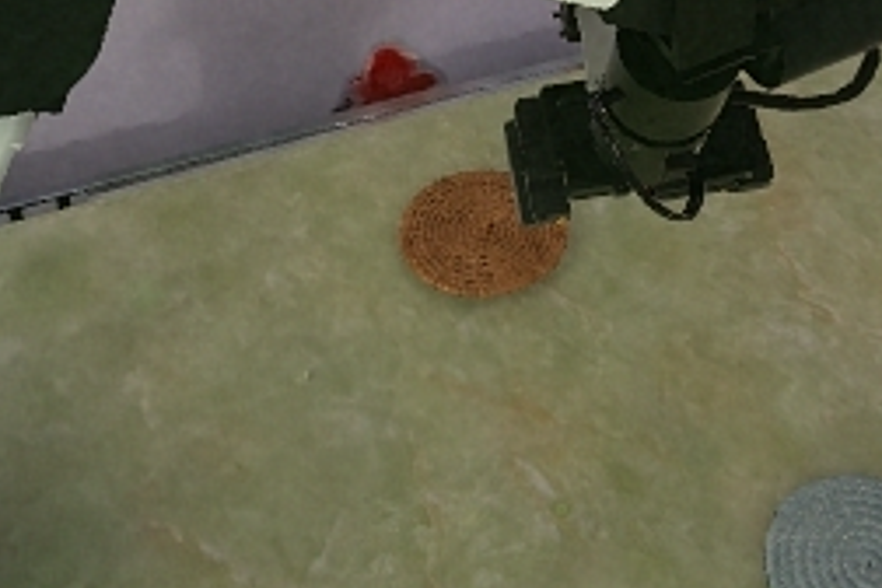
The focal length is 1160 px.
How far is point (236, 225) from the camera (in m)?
0.74
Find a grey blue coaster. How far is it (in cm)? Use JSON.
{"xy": [876, 582], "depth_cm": 58.8}
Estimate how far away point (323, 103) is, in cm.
88.5
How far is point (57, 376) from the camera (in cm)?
65.6
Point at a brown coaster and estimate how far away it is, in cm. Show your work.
Location: (502, 257)
Endpoints: (399, 232), (566, 232)
Span in pixels = 566 - 399 = 167 px
Actual span: about 10.6 cm
Depth = focal length * actual span / span in pixels = 1160 * 10.6 / 167 = 73.6 cm
